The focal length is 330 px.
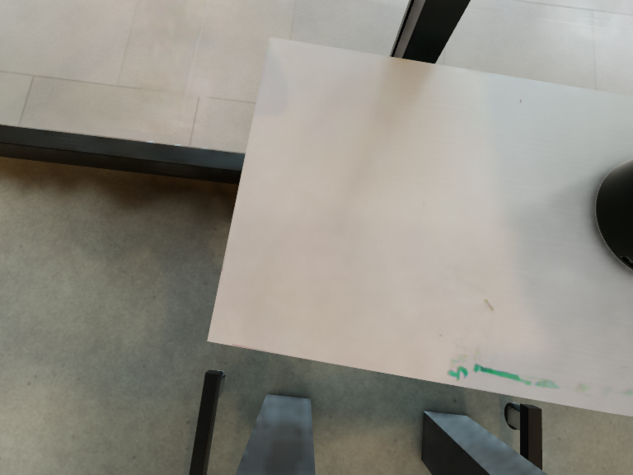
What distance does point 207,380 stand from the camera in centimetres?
93.2

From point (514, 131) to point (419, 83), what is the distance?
0.138 m

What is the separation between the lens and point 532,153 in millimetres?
428

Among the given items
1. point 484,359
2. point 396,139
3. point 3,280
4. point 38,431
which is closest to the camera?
point 484,359

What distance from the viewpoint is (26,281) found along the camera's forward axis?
3.569ft

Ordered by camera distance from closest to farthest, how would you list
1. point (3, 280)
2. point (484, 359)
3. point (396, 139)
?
point (484, 359) < point (396, 139) < point (3, 280)

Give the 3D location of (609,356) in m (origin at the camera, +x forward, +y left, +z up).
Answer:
(0.387, -0.339, -0.138)

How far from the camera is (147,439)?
40.12 inches

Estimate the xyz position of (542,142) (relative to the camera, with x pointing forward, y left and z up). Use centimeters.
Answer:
(43.1, -29.2, 12.3)

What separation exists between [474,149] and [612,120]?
19.4 cm

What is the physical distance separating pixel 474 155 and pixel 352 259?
8.13 inches

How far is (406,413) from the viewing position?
1059mm

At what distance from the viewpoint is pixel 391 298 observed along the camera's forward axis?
0.389 m

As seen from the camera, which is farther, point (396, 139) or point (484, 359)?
point (396, 139)

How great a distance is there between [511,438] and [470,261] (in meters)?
0.993

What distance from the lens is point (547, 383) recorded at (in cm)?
37.9

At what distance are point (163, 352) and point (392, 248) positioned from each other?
0.949 metres

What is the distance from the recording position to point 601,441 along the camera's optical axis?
1.065 metres

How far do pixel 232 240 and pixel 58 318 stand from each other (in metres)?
1.025

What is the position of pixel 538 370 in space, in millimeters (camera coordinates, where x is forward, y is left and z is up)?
(381, -253, -152)

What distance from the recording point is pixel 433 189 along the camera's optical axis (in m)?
0.415

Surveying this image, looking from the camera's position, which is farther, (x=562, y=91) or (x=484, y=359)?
(x=562, y=91)

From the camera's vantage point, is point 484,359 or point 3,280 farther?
point 3,280
